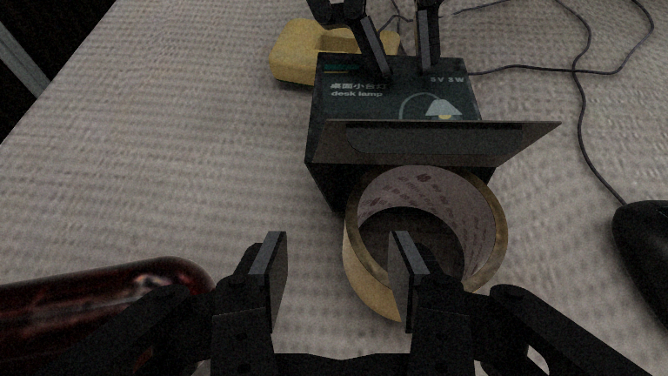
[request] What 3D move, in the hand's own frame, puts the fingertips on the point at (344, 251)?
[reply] Right 0.5cm, then down 3.2cm, then forward 7.0cm
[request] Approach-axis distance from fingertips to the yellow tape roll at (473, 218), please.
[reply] 7.8cm
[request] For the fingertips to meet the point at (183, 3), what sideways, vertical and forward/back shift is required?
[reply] Left 18.3cm, then up 15.9cm, then forward 34.3cm
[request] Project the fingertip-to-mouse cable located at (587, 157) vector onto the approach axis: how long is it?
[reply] 15.4cm
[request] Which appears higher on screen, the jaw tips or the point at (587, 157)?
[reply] The point at (587, 157)
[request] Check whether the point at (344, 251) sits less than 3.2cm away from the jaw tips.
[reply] Nope
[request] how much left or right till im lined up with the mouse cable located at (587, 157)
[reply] Right 20.4cm
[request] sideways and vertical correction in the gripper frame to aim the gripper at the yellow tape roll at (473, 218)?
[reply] Right 8.6cm, then down 1.4cm
